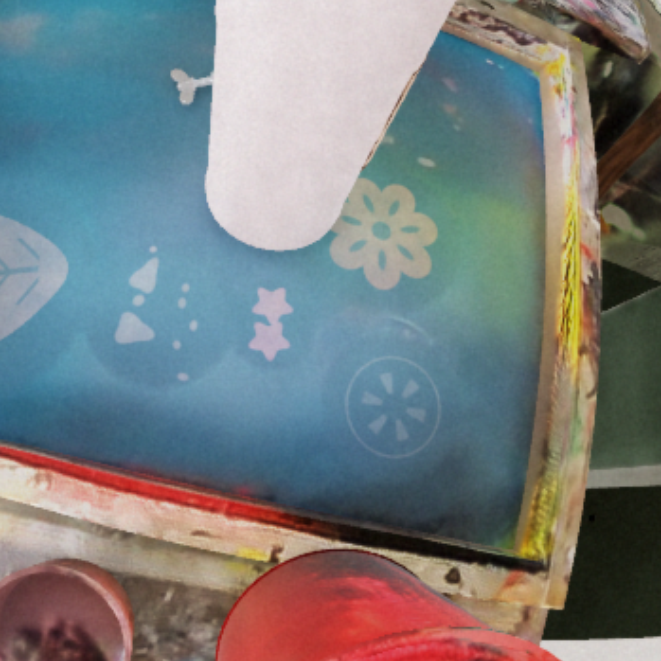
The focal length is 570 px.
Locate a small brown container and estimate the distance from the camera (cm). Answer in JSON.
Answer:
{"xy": [48, 658], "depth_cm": 23.4}

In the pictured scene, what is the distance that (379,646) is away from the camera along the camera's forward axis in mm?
114

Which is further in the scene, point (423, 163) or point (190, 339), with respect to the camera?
point (423, 163)

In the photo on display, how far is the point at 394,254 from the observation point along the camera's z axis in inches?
13.93

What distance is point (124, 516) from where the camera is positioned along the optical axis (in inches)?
9.70

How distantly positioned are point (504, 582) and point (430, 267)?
0.635 ft

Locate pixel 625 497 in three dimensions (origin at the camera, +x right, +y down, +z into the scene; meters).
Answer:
(0.423, 0.219, 0.705)

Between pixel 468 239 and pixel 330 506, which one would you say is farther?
pixel 468 239

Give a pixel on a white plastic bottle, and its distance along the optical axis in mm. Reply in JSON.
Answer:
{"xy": [298, 78], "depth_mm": 186}

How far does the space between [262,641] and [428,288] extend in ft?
0.805

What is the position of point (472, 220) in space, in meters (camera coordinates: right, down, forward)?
(0.097, -0.075, 0.376)

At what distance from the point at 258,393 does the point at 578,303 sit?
0.209 m

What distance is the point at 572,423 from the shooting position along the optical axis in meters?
0.320

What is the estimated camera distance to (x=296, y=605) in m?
0.172

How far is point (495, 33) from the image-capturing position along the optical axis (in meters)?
0.419

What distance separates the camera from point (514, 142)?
408 millimetres

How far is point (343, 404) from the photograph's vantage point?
0.320 m

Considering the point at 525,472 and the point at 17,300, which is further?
the point at 525,472

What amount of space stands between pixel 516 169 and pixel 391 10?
0.274m
